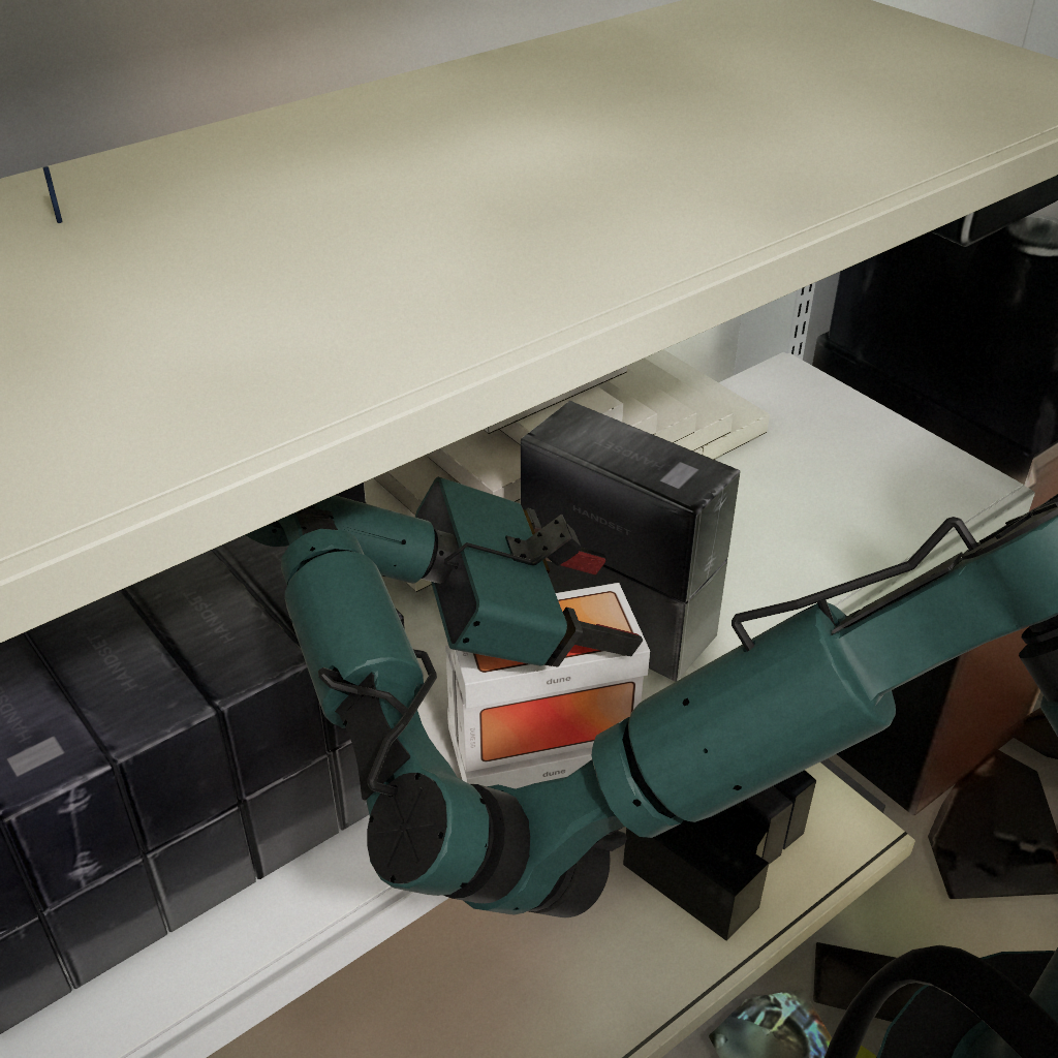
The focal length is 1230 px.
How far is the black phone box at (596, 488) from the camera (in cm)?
106.7
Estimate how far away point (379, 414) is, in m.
0.681
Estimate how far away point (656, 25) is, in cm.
118.7
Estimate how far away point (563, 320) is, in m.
0.760
